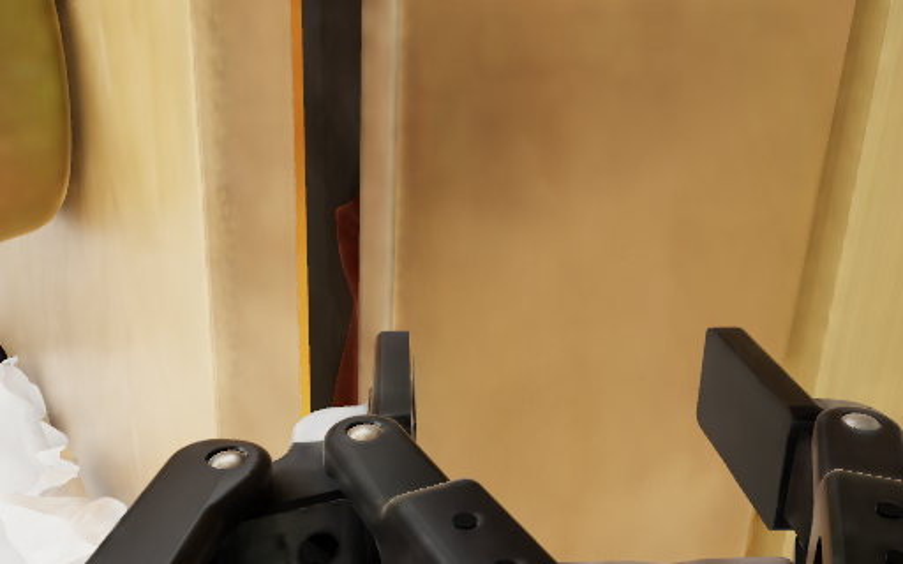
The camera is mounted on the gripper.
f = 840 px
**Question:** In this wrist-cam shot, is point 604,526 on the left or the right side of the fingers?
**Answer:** Right.

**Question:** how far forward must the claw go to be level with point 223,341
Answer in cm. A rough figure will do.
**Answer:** 2 centimetres.

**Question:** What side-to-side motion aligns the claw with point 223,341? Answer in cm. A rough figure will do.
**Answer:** 7 centimetres left.

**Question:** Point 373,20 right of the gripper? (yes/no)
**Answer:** No.

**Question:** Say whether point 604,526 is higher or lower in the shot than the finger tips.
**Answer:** Lower.

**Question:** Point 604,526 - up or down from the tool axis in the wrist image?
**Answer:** Down.

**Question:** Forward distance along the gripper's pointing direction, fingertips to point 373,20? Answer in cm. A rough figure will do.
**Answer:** 5 centimetres.

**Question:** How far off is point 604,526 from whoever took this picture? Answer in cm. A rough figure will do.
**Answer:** 31 centimetres.

